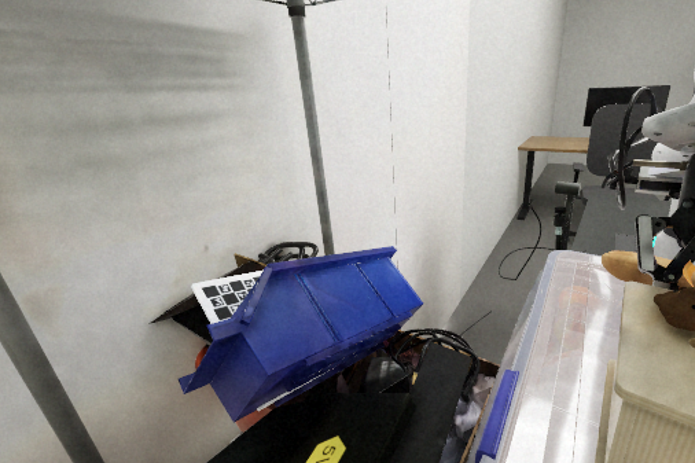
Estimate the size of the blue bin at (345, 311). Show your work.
Real span ≈ 35.0 cm
Edges: (181, 387), (395, 266)
Apparent span = √((395 - 181)² + (387 - 266)²) = 246 px
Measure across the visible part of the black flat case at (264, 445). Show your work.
Real span ≈ 4.7 cm
Edges: (250, 427), (274, 458)
Apparent span = √((274 - 250)² + (458 - 427)²) = 39 px
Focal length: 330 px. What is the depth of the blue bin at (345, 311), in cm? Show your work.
Depth = focal length × real span / apparent span = 330 × 35.0 / 246 = 47.0 cm
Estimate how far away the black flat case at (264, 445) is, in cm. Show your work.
Depth = focal length × real span / apparent span = 330 × 4.7 / 39 = 39.8 cm
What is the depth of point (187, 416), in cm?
62.7
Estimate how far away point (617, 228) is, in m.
1.374
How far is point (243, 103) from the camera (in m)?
0.632
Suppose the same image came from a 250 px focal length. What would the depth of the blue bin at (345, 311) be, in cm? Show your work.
Depth = focal length × real span / apparent span = 250 × 35.0 / 246 = 35.6 cm
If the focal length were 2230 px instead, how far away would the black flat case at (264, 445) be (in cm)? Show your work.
Depth = focal length × real span / apparent span = 2230 × 4.7 / 39 = 268.7 cm
